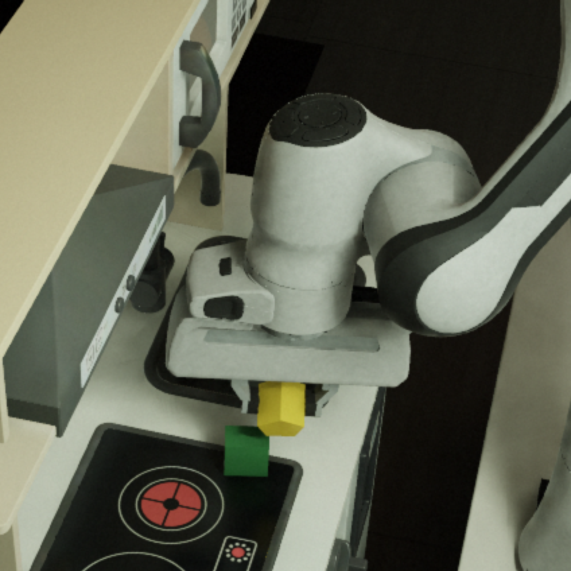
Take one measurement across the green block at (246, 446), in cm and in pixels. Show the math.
True size ~ 4.4 cm
Opposite edges: (245, 475), (247, 425)
Apparent size = sqrt((247 - 245)**2 + (475 - 425)**2) = 50 px
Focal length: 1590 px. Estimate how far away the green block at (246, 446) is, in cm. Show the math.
Distance = focal length * true size / apparent size = 1590 * 4.4 / 50 = 139.9 cm
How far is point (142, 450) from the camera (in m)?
1.42
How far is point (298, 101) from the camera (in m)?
1.18
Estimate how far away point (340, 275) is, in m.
1.22
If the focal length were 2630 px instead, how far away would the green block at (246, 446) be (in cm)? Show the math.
Distance = focal length * true size / apparent size = 2630 * 4.4 / 50 = 231.4 cm
